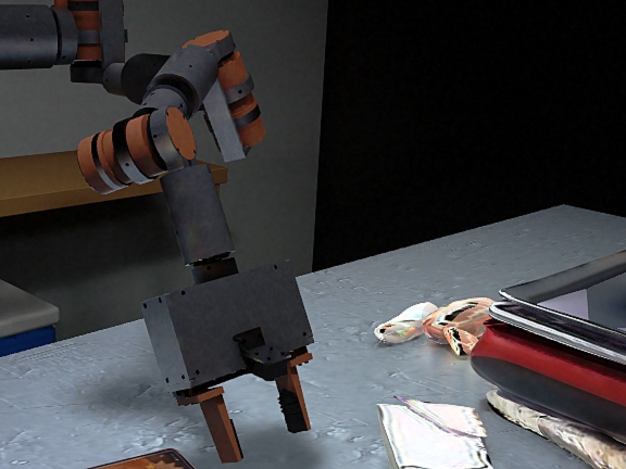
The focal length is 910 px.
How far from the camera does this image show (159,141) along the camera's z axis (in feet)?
2.67

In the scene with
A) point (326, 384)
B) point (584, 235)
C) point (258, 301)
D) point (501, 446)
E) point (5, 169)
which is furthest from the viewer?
point (5, 169)

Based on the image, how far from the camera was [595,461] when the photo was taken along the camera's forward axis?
925 millimetres

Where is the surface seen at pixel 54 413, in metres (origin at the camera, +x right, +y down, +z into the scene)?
(-0.282, 0.195, 0.991)

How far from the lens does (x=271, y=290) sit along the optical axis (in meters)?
0.84

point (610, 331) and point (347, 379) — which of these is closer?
point (610, 331)

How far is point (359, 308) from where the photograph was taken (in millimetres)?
1375

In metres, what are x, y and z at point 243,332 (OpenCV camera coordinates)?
(-0.061, 0.087, 0.809)

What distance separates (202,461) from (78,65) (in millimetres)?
737

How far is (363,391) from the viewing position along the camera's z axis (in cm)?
109.4

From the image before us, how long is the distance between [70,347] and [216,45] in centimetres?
42.9

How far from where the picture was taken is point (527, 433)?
1.01m

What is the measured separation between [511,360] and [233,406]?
0.31 m

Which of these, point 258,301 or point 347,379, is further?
point 347,379

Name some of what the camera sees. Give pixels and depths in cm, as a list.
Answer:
- raw meat scraps [388,332]: 122.2 cm
- small meat scrap [453,336]: 120.0 cm

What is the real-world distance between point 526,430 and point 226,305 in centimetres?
41.1

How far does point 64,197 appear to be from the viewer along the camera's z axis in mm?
2259

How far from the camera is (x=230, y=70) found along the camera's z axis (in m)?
1.10
